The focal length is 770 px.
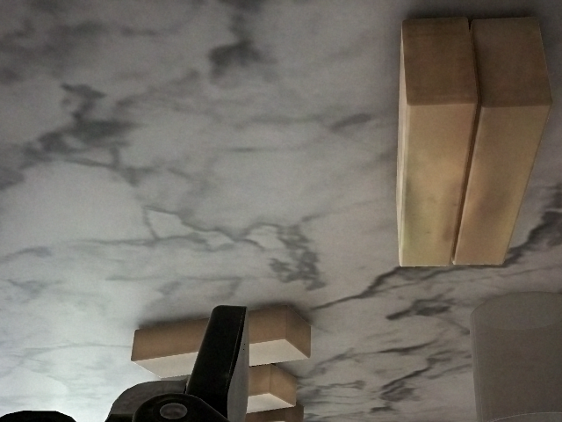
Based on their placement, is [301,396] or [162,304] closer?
[162,304]

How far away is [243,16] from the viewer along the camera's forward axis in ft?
0.578

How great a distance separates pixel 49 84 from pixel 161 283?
0.119m

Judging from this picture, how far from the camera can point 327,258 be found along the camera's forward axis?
279 mm

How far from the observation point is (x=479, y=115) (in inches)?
6.50

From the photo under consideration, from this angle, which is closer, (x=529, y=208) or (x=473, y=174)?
(x=473, y=174)

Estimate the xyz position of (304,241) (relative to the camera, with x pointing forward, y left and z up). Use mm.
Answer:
(268, -8, -11)

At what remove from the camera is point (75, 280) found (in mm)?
302

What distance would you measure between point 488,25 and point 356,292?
5.94 inches

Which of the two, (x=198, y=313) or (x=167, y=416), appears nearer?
(x=167, y=416)

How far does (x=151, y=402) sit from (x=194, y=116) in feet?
0.358

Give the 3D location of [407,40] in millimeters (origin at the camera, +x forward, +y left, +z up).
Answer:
(170, -28, 38)

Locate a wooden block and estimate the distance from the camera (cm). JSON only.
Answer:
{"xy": [428, 69], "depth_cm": 16.5}

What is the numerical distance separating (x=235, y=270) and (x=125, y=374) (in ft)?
0.460

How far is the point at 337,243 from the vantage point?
10.56 inches

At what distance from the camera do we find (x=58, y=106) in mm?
208

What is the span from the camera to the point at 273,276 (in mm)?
293

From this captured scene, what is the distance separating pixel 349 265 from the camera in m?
0.283
